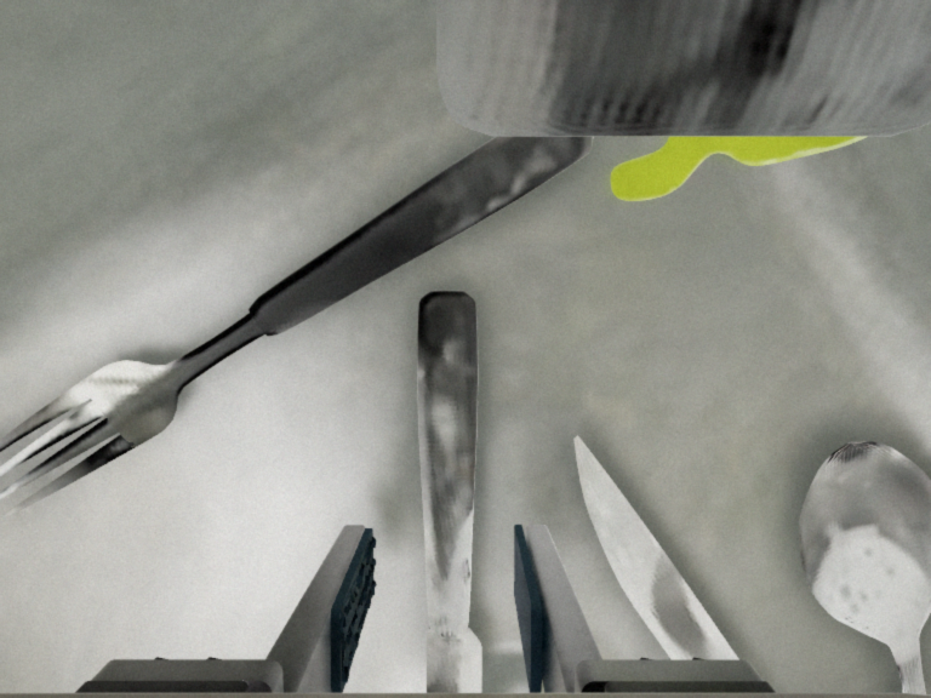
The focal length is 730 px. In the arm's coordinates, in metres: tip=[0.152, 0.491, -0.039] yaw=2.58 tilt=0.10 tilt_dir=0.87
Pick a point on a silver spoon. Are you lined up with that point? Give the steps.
Silver spoon: at (857, 581)
Spot straight below the gripper: (445, 554)
Error right in the picture ≈ 0.117 m
Error up in the picture ≈ -0.010 m
Picture right, in the arm's axes = (cos(yaw), sin(yaw)) = (cos(2.58), sin(2.58)) = (-0.846, 0.533)
Picture up, in the arm's axes = (-sin(yaw), cos(yaw)) = (-0.533, -0.846)
Move = error right × picture right + error up × picture up = 0.117 × (-0.846, 0.533) + (-0.010) × (-0.533, -0.846) = (-0.094, 0.071) m
New position = tip + move = (0.152, 0.491) + (-0.094, 0.071) = (0.058, 0.562) m
Distance to move = √((-0.094)² + 0.071²) = 0.118 m
Lined up (within 0.02 m)? 0.118 ≥ 0.02, so no
